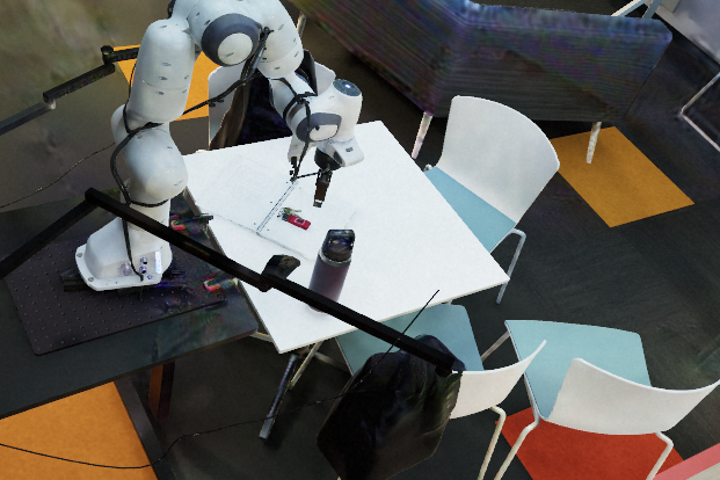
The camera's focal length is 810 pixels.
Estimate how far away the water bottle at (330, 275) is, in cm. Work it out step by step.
True size: about 8.5 cm
Endpoints: (313, 269), (345, 280)
Size in the image = sqrt((345 - 313)^2 + (280 - 269)^2) = 34 px
Depth = focal length * true size / size in the image = 810 * 8.5 / 34 = 202.5 cm
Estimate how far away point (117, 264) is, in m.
1.840
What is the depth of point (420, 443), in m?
2.247
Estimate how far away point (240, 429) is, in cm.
267.8
